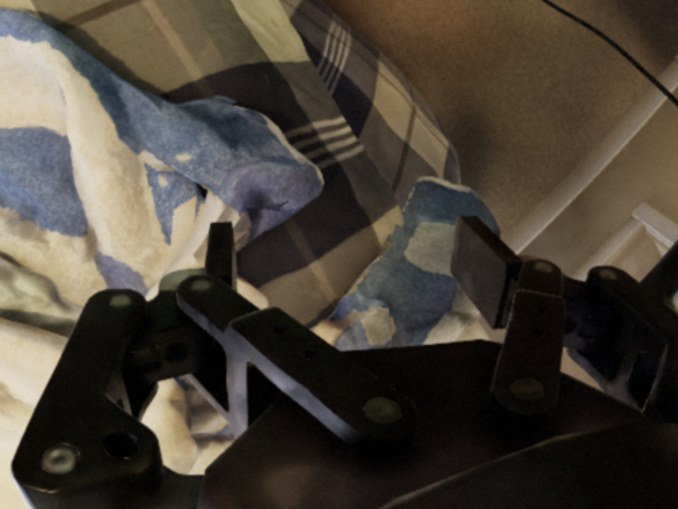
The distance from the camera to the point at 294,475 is 7.5 cm.
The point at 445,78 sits 125.6 cm from the camera.
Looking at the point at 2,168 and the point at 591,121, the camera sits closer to the point at 2,168.
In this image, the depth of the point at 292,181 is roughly 30.8 cm.
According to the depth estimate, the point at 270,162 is 29.9 cm from the camera.
